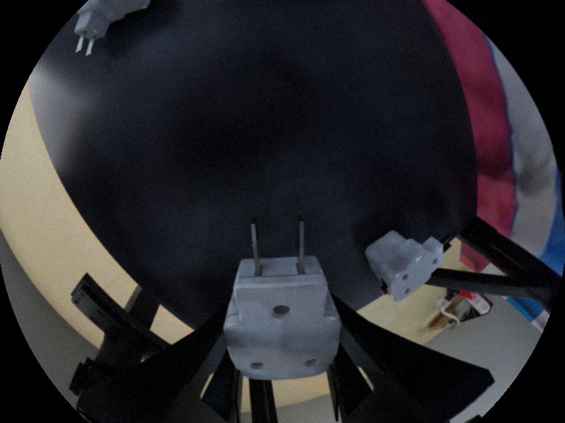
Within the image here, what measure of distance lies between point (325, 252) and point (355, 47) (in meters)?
0.17

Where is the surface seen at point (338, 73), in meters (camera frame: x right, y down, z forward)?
(0.040, -0.098, 0.112)

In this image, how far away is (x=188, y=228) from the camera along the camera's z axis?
141mm

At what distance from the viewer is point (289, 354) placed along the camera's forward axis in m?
0.06

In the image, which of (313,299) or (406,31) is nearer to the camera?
(313,299)

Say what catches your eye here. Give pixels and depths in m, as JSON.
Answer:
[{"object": "white electrical fitting", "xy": [395, 271], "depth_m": 0.129}]

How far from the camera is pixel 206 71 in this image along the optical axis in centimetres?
10.1

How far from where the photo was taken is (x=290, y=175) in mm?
137

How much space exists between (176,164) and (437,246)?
21.1cm

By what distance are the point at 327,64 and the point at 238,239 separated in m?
0.15

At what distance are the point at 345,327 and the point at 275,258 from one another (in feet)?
0.11

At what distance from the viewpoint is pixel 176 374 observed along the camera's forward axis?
30 millimetres

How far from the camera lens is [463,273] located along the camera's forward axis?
0.16 m

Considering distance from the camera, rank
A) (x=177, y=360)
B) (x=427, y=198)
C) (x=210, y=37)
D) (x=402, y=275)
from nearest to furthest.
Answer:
(x=177, y=360) → (x=210, y=37) → (x=402, y=275) → (x=427, y=198)

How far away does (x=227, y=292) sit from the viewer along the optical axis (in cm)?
17.0

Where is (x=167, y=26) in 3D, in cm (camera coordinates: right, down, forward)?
(-8.3, -13.4, 8.0)

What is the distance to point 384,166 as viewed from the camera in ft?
0.47

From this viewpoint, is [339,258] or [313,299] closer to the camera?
[313,299]
